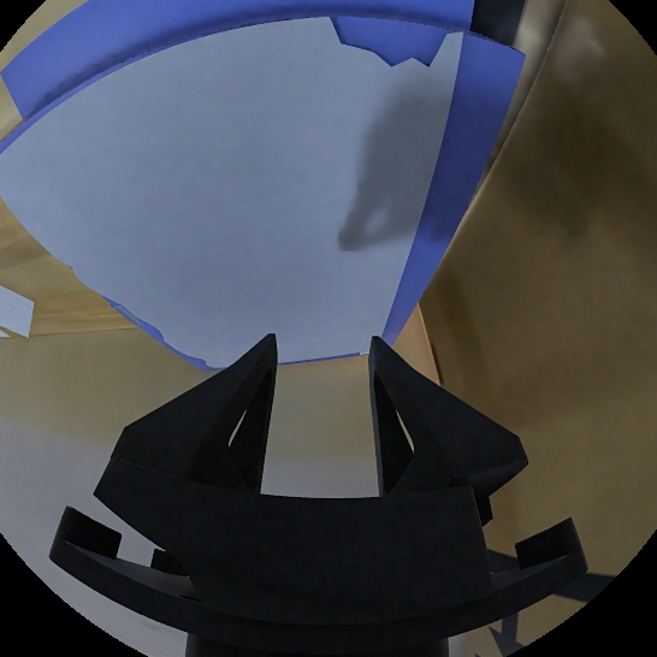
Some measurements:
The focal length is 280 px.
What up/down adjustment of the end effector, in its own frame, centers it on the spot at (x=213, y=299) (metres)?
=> Down 0.012 m
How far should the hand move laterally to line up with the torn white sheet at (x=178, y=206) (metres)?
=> Left 0.062 m
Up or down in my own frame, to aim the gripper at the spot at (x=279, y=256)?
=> Up
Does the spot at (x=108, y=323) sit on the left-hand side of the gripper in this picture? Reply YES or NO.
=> YES
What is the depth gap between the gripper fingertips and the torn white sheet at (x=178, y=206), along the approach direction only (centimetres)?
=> 1.8 cm
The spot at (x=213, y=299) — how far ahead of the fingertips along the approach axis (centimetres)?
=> 5.5 cm
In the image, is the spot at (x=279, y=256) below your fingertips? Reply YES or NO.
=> NO
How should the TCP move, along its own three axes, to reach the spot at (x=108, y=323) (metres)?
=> Left 0.314 m / down 0.121 m / forward 0.157 m
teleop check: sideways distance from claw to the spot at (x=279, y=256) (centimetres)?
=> Left 2.4 cm
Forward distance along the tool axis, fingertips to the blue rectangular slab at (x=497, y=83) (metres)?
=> 0.012 m
